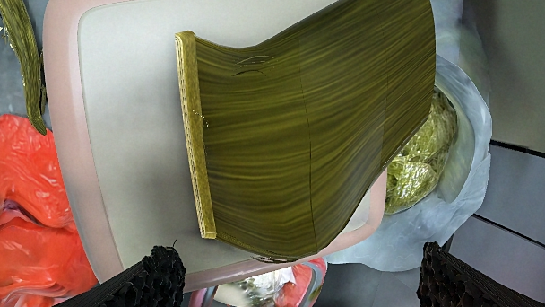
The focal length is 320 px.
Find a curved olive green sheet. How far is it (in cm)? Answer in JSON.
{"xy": [258, 128], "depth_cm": 17.0}
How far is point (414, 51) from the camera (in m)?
0.199
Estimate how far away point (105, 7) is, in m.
0.164
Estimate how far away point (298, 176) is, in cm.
14.8
